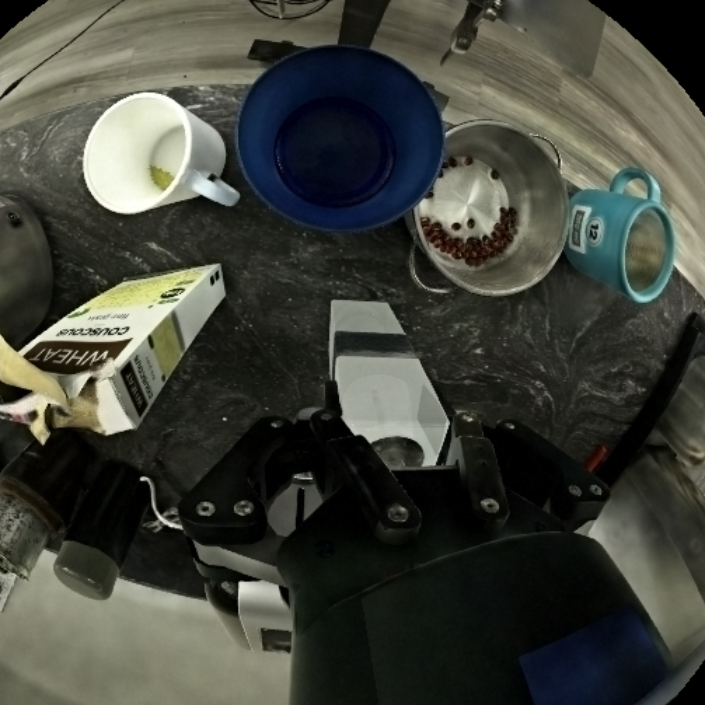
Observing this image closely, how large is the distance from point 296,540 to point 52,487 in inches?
14.88

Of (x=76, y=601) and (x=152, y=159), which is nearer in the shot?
(x=152, y=159)

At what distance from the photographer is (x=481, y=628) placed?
0.087ft

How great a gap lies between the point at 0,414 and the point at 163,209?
191 mm

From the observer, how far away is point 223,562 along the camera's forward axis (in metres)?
0.069

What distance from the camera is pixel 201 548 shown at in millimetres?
67

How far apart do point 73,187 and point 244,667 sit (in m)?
0.602

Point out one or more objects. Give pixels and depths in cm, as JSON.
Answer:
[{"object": "blue plastic cup", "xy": [348, 159], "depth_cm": 16.3}, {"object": "turquoise mug", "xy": [608, 245], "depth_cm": 18.3}, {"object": "white cup", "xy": [195, 152], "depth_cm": 13.9}, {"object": "silver metal pot", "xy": [543, 224], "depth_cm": 21.5}]

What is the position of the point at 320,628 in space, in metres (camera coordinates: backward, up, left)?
(-0.038, -0.044, 0.004)

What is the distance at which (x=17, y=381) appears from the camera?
8.6 cm

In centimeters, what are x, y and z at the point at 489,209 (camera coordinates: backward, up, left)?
(-23.6, 11.9, -11.4)

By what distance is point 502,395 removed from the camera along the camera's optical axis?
0.330 metres

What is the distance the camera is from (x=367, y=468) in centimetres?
8.7

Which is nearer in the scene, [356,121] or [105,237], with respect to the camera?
[356,121]

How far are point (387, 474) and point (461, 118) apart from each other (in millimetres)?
1221

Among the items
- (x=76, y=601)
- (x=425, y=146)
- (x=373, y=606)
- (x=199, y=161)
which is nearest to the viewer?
(x=373, y=606)

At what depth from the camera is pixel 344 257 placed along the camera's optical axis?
0.822 ft

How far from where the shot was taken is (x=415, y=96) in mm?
109
